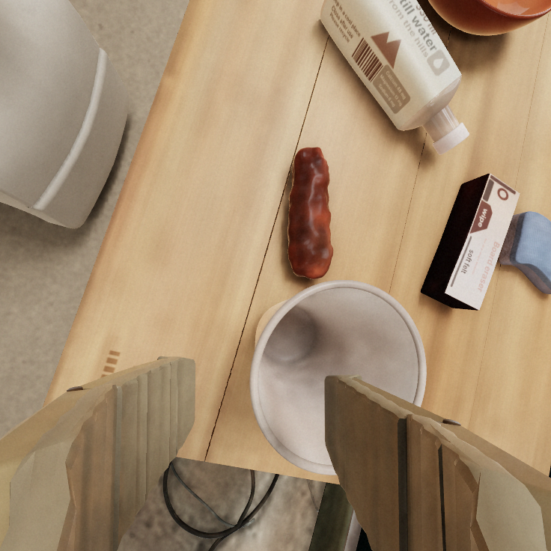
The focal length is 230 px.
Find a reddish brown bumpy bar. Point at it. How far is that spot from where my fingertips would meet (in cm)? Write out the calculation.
Where the fingertips would meet: at (262, 399), depth ≈ 10.3 cm
Reddish brown bumpy bar: at (304, 198), depth ≈ 22.2 cm
Forward = object depth − fingertip depth = 22.2 − 10.3 = 11.9 cm
Right of the fingertips ≈ 3.8 cm
Down from the fingertips ≈ -13.0 cm
Total distance = √(forward² + right² + down²) = √(11.9² + 3.8² + (-13.0)²) = 18.0 cm
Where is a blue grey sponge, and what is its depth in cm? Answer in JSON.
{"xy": [525, 243], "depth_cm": 28.9}
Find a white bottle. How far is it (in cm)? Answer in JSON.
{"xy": [380, 49], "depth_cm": 23.4}
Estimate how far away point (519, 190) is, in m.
0.318
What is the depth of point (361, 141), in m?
0.271
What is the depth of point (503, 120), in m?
0.315
